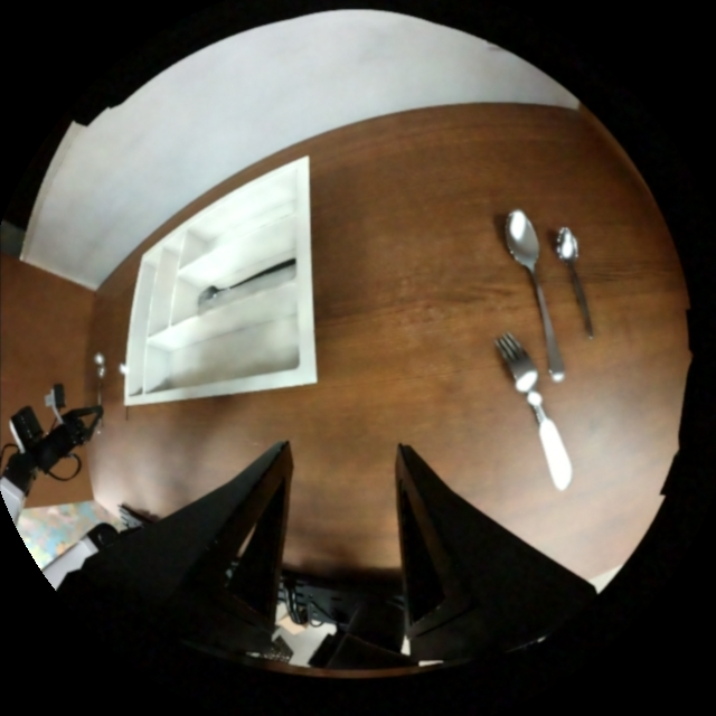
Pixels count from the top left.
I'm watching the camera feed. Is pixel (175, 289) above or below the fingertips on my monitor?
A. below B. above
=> B
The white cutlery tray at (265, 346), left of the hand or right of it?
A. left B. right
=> A
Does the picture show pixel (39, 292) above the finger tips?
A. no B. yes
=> B
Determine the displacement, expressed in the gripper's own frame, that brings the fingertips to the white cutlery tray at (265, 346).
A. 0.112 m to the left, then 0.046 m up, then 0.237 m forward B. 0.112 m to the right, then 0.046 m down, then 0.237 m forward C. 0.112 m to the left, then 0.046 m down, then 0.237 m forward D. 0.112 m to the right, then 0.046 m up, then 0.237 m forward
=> C
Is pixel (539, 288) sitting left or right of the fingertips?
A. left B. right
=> B
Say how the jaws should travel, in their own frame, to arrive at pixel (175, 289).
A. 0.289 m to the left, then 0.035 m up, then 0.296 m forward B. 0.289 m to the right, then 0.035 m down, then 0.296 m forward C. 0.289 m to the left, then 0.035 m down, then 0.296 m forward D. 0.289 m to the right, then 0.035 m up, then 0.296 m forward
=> A
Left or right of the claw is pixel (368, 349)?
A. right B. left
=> A
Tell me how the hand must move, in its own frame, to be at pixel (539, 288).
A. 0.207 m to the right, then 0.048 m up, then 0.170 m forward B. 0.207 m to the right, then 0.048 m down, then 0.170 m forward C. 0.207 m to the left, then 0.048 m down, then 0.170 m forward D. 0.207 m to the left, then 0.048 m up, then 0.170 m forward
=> A
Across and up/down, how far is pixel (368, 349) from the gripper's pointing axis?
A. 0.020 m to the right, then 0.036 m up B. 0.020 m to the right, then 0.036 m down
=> B
